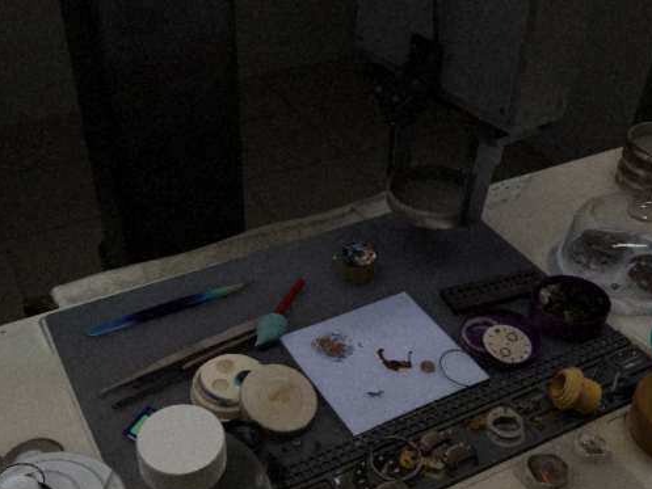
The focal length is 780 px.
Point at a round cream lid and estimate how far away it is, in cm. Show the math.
Position in the image: (272, 409)
Edges: (245, 376), (309, 422)
Apparent size = sqrt((309 - 245)**2 + (422 - 376)**2) = 79 px
Real size ~ 4.6 cm
Distance = focal length * real size / apparent size = 780 * 4.6 / 79 = 45.4 cm
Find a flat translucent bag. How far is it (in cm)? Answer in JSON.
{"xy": [618, 480], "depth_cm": 42.5}
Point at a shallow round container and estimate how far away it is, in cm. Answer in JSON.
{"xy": [412, 185], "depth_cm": 57.0}
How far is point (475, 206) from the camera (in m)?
0.51
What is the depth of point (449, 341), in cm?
50.3
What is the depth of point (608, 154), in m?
0.70
